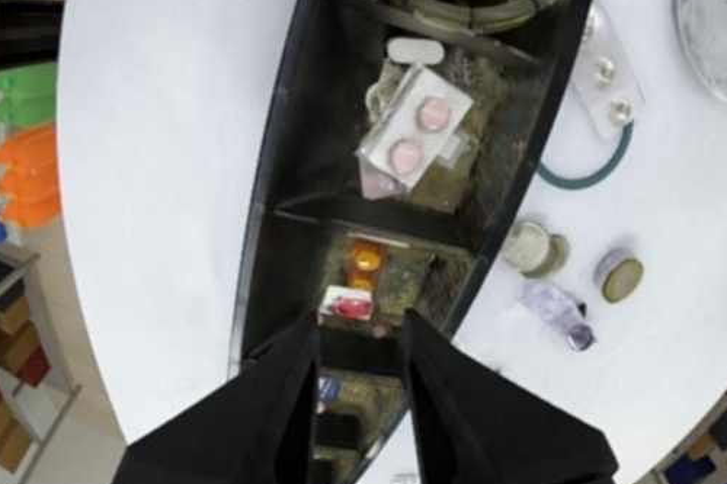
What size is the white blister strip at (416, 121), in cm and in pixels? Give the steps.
Real size ≈ 3.9 cm
Edge pixels: (383, 171), (444, 80)
Size in pixels = √((444 − 383)² + (171 − 80)²) = 110 px
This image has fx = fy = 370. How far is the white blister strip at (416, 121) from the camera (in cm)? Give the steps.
Distance from the camera = focal length × real size / size in pixels = 370 × 3.9 / 110 = 13.1 cm
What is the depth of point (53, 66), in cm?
88.4
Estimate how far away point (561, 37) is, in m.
0.091
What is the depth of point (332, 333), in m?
0.167
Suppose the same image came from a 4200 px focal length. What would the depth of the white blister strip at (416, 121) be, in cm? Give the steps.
Distance from the camera = focal length × real size / size in pixels = 4200 × 3.9 / 110 = 148.9 cm
